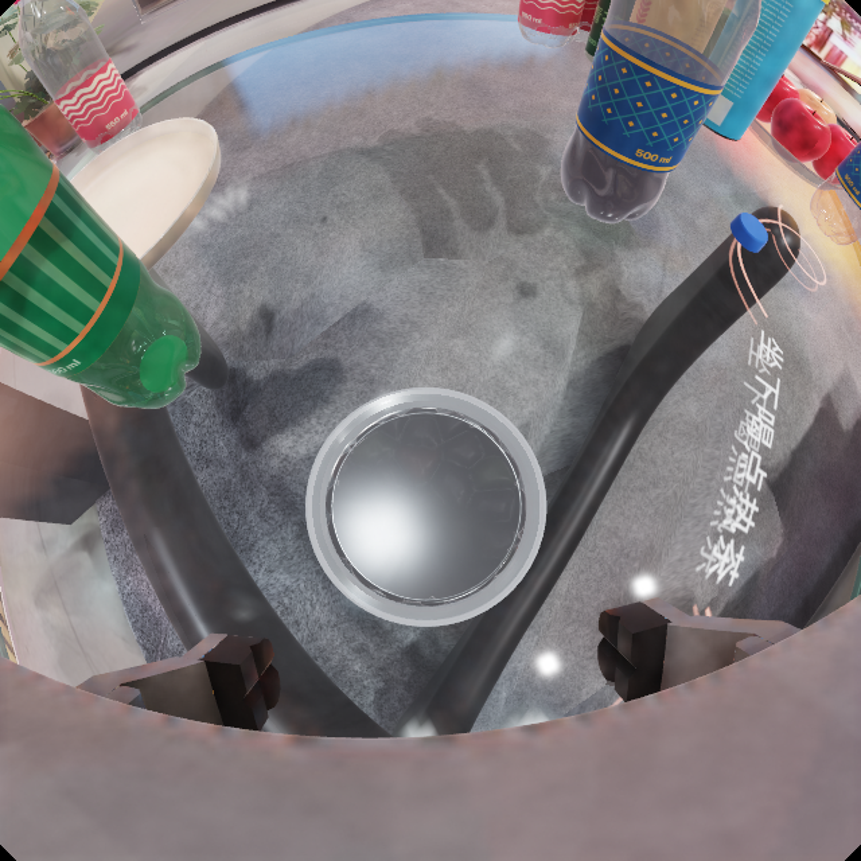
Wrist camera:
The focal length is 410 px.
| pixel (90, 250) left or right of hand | Left |
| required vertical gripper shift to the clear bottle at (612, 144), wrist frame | Up 19.9 cm |
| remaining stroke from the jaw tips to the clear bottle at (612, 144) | 6.0 cm |
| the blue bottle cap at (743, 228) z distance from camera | 21.2 cm |
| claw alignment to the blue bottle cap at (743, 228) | Right 22.6 cm; up 20.6 cm |
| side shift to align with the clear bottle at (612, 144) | Right 9.0 cm |
